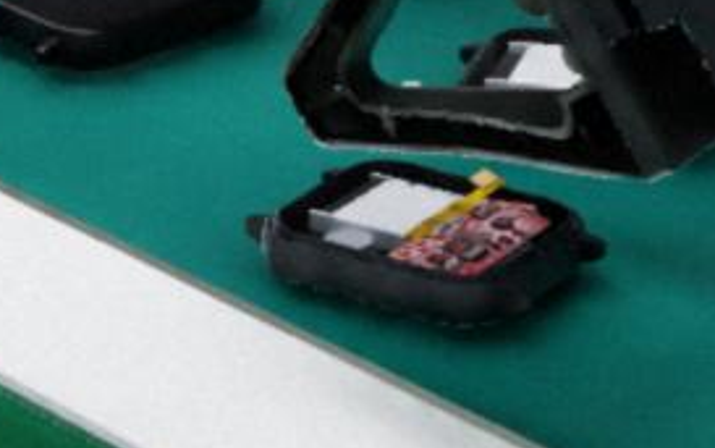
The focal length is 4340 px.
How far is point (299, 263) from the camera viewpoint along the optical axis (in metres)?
0.702

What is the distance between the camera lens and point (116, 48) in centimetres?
78.6

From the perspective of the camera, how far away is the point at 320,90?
670mm

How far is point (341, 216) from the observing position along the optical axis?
0.712 meters

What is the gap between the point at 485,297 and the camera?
687mm

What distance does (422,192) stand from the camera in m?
0.719

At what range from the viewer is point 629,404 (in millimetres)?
666

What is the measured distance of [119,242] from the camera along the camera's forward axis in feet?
2.407

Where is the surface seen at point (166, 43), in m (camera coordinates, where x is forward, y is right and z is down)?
(0.793, -0.035, -0.033)

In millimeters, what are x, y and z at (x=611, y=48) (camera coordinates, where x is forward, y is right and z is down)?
(612, 36, -25)

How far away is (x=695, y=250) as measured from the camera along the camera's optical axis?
0.716 meters

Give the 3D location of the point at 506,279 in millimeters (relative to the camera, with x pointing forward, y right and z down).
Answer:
(688, 24, 9)
